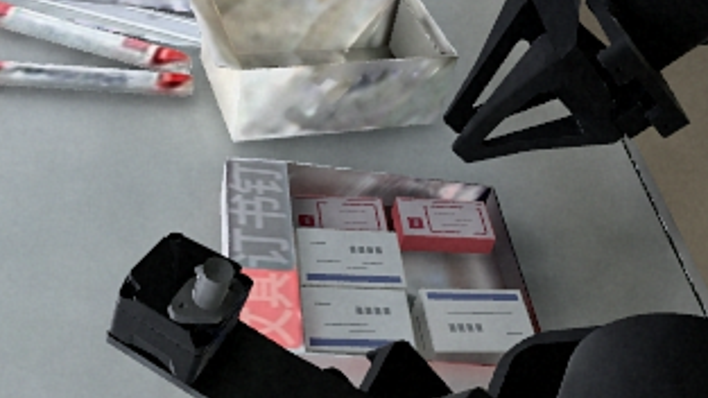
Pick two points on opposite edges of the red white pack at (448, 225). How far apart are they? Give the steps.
Physical size ≈ 5.6 cm
Edges: (394, 223), (492, 228)
Size in the image = sqrt((492 - 394)^2 + (228 - 223)^2) = 98 px
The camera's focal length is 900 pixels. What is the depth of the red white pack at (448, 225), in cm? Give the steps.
Depth = focal length * physical size / size in the image = 900 * 5.6 / 98 = 51.4 cm
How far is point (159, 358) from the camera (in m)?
0.224
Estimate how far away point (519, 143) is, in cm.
45.3
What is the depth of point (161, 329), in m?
0.212
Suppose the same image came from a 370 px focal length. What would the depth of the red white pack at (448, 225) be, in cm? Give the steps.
Depth = focal length * physical size / size in the image = 370 * 5.6 / 98 = 21.1 cm
